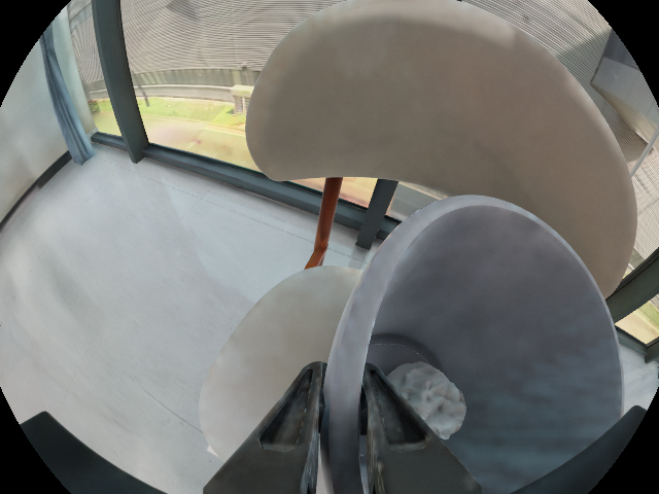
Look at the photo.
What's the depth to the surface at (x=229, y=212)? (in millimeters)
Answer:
~1018 millimeters.
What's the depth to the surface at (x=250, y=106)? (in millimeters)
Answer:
~188 millimeters.
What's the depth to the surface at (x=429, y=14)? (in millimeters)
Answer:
~140 millimeters.
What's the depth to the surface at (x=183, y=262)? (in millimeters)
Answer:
~843 millimeters.
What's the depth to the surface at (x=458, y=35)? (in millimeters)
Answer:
~148 millimeters.
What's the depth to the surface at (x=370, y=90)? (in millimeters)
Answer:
~198 millimeters.
